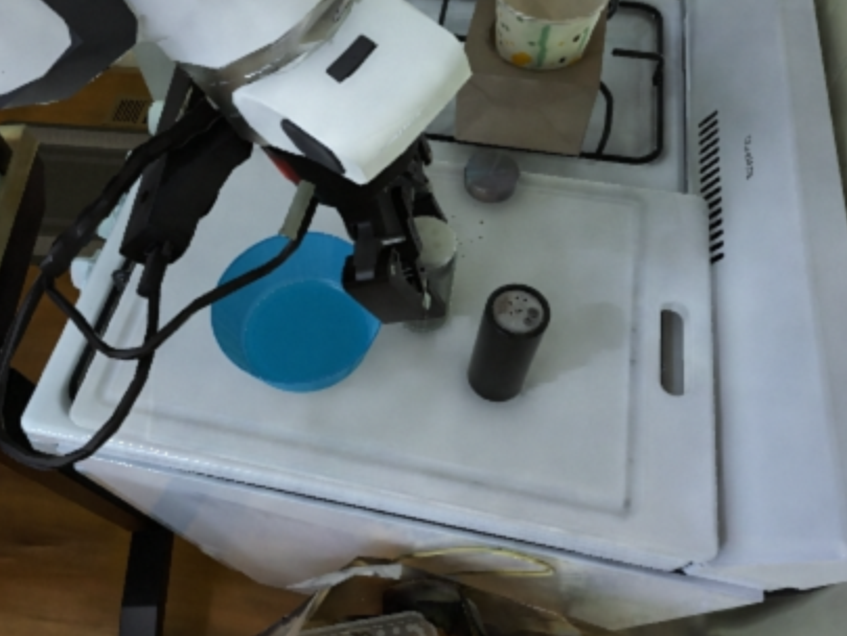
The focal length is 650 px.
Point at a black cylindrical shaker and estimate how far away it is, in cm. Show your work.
Pixel: (509, 335)
Endpoints: (476, 332), (537, 352)
Size in the image = √((537 − 476)² + (352 − 332)²) = 64 px
Real size ≈ 3.8 cm
Distance = focal length × real size ÷ size in the image = 650 × 3.8 ÷ 64 = 38.6 cm
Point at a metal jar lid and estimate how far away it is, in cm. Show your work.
Pixel: (492, 178)
Endpoints: (464, 176), (518, 176)
Size in the image = 518 − 464 = 54 px
Real size ≈ 4.4 cm
Distance = focal length × real size ÷ size in the image = 650 × 4.4 ÷ 54 = 53.0 cm
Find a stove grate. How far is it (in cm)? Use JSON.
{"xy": [659, 70], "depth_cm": 63.8}
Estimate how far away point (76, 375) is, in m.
0.526
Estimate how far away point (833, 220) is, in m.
0.435
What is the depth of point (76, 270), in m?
0.634
